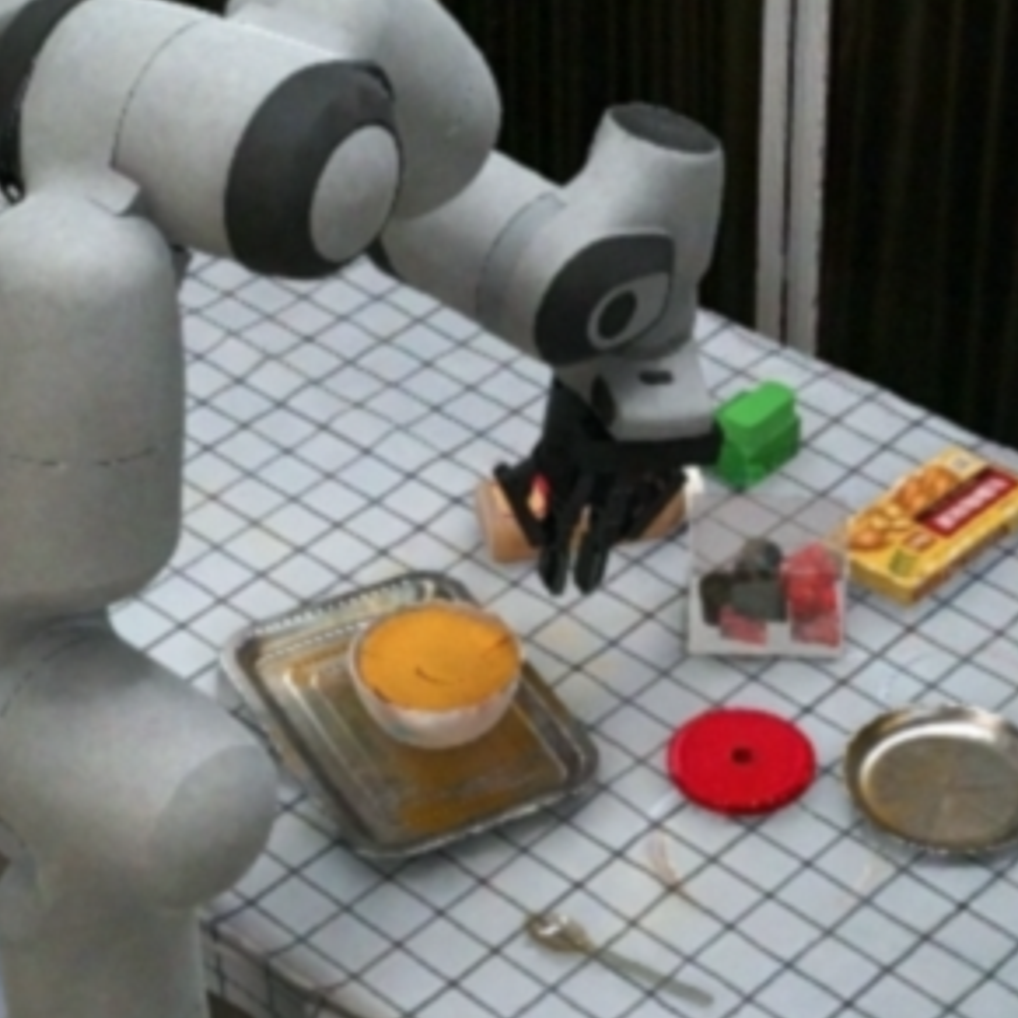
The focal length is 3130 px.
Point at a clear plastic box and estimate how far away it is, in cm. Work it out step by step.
Pixel: (760, 568)
Endpoints: (690, 572), (846, 578)
Span in pixels = √((846 - 690)² + (578 - 572)²) = 156 px
True span ≈ 10.6 cm
Distance = focal length × true span / span in pixels = 3130 × 10.6 / 156 = 212.7 cm
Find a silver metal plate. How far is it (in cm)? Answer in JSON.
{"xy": [932, 750], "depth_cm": 209.1}
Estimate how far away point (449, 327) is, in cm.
249.7
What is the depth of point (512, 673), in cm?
209.0
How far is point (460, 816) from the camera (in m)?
2.052
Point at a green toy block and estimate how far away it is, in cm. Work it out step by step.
Pixel: (771, 439)
Endpoints: (741, 489), (768, 381)
Span in pixels = √((768 - 741)² + (489 - 381)²) = 111 px
True span ≈ 8.3 cm
Distance = focal length × true span / span in pixels = 3130 × 8.3 / 111 = 234.0 cm
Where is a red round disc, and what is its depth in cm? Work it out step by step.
Pixel: (764, 753)
Endpoints: (669, 762), (815, 762)
Span in pixels = 815 - 669 = 146 px
True span ≈ 9.7 cm
Distance = focal length × true span / span in pixels = 3130 × 9.7 / 146 = 208.0 cm
